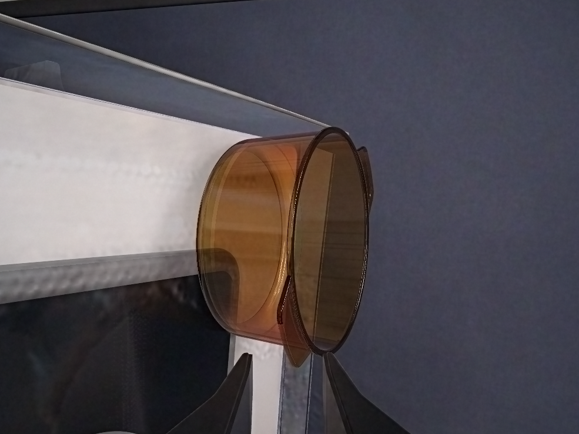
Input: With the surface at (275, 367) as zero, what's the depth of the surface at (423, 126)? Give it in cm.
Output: 12.8 centimeters.
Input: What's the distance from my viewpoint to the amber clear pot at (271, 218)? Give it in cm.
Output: 17.8 centimeters.
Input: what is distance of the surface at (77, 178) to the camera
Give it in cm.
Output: 15.4 centimeters.
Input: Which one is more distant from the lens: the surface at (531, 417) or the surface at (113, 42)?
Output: The surface at (113, 42).
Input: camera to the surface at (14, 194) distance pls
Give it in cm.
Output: 13.8 centimeters.
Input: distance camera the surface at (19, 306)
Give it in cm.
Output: 13.7 centimeters.
